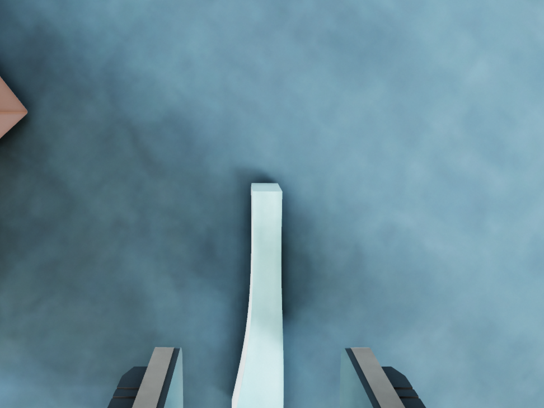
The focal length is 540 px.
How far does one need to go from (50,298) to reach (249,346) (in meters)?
0.071

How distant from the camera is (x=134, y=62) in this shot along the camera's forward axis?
0.170 meters

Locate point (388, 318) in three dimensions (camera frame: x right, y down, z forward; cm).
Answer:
(3.9, 3.9, 18.9)

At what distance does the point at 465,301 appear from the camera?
0.189 m

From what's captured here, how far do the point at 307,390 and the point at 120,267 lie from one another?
0.078 m

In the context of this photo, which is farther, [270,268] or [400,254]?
[400,254]

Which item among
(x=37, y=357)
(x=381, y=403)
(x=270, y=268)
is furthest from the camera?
(x=37, y=357)

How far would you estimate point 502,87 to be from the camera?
0.178 m

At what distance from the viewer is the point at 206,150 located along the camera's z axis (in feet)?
0.576

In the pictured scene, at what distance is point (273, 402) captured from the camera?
6.70 inches

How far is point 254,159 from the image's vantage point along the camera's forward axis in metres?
0.177

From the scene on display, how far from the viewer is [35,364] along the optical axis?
0.184 meters

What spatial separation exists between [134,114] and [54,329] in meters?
0.079

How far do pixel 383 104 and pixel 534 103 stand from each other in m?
0.049

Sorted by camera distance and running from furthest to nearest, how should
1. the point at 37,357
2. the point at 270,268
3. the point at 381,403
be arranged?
the point at 37,357 → the point at 270,268 → the point at 381,403

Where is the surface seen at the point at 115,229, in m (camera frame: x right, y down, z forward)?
(-0.052, 0.008, 0.178)

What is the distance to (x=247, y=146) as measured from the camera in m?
0.176

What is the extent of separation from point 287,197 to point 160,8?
73mm

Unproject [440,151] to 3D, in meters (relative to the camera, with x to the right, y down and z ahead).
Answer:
(0.055, -0.017, 0.180)

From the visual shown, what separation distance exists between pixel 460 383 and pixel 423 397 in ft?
0.044

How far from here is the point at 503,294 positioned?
0.622 ft

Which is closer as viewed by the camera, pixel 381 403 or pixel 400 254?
pixel 381 403
